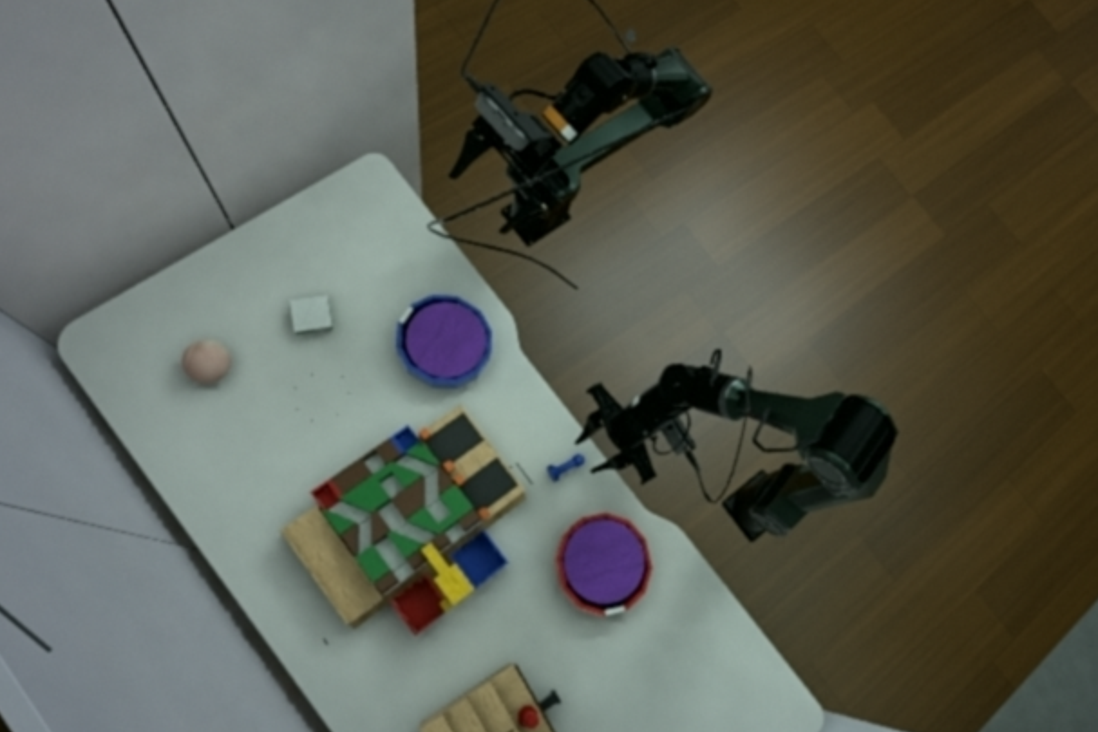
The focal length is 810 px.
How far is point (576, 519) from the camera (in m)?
1.30
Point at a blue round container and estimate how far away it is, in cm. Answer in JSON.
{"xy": [454, 382], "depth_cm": 128.4}
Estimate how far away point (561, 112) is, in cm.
107.3
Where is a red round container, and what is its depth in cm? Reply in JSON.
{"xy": [563, 541], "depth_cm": 124.7}
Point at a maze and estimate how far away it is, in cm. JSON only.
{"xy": [416, 590], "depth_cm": 122.0}
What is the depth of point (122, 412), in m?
1.22
